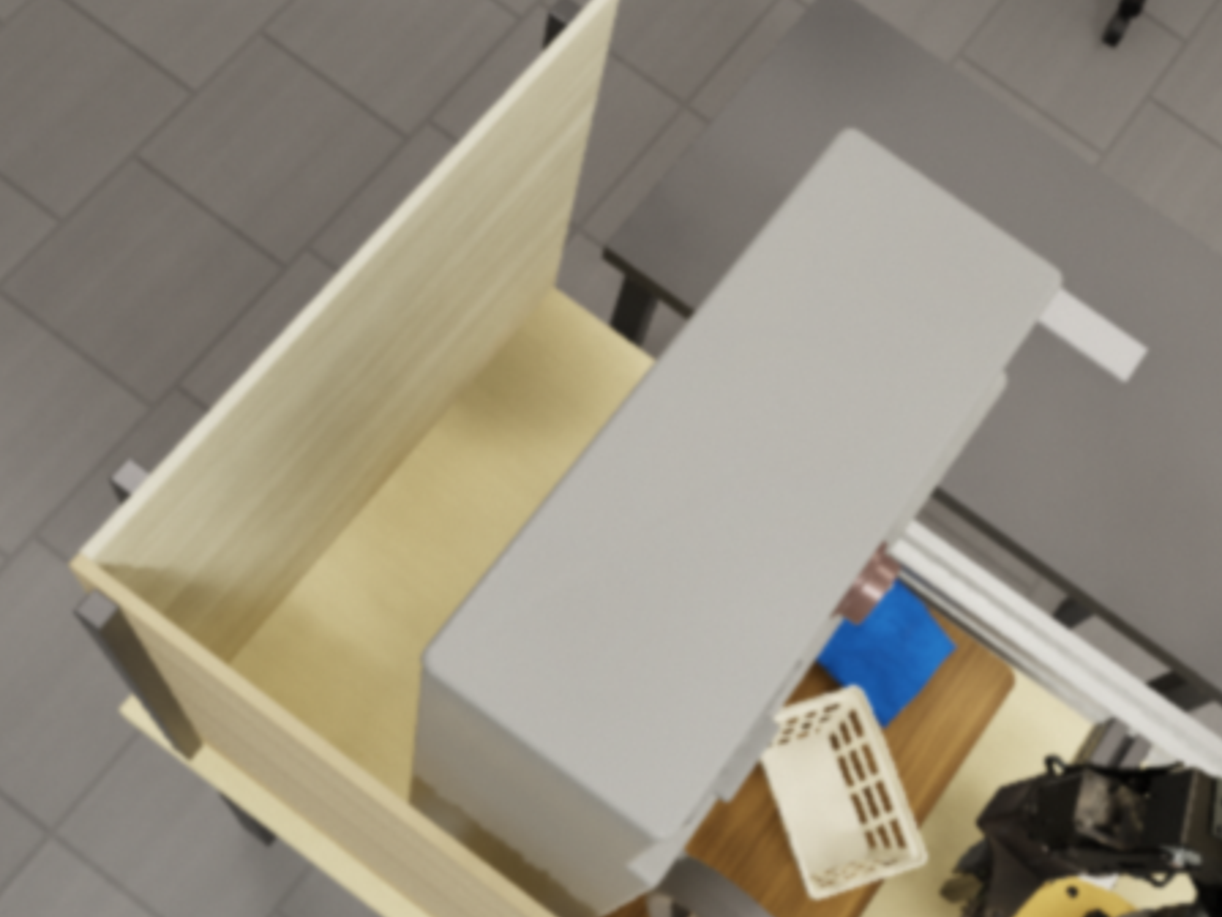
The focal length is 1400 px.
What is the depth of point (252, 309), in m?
2.144
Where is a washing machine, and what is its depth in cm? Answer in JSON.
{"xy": [696, 626], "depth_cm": 66.1}
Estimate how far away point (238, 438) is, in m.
0.915
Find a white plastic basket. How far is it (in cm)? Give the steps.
Pixel: (795, 765)
Endpoints: (805, 701), (869, 881)
Span in pixels = √((869 - 805)² + (881 - 701)²) = 191 px
Physical span ≈ 14.6 cm
Distance = focal length × physical span / span in pixels = 1400 × 14.6 / 191 = 107.0 cm
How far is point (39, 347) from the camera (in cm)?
208.7
